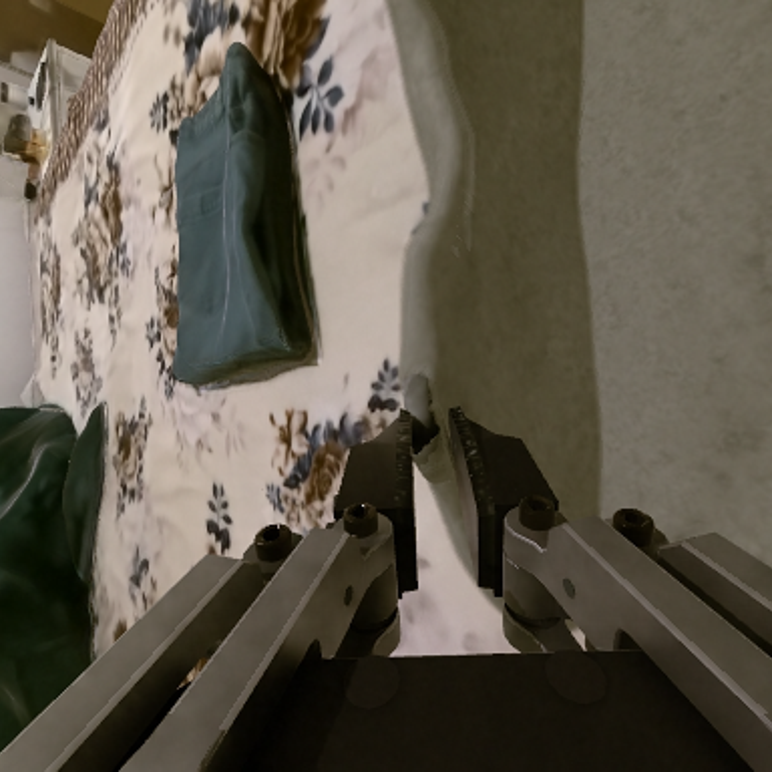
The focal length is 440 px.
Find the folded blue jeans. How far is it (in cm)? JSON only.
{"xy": [232, 298], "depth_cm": 43.3}
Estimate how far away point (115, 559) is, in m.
0.85
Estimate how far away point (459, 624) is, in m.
0.32
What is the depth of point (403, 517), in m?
0.08
